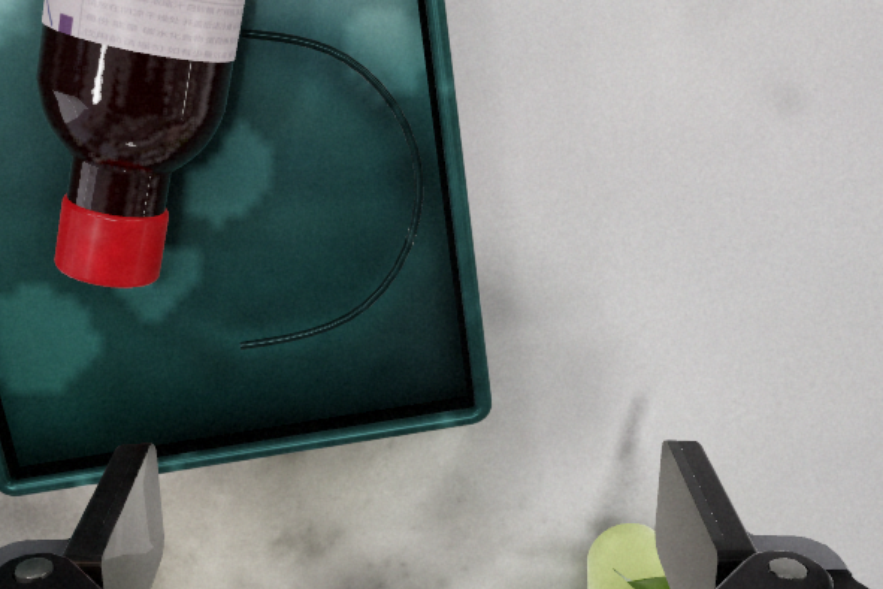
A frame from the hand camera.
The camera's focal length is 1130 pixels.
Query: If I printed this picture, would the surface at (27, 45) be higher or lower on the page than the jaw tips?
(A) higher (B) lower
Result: A
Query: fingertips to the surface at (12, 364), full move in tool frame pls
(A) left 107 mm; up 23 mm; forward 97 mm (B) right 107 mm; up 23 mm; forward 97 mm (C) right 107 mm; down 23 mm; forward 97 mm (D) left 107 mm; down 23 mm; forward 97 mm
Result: D
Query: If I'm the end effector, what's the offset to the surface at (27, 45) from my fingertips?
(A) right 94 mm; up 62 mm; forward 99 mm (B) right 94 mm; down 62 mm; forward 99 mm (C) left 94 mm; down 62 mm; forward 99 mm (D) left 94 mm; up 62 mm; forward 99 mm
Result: D
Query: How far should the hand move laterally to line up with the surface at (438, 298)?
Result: right 9 mm
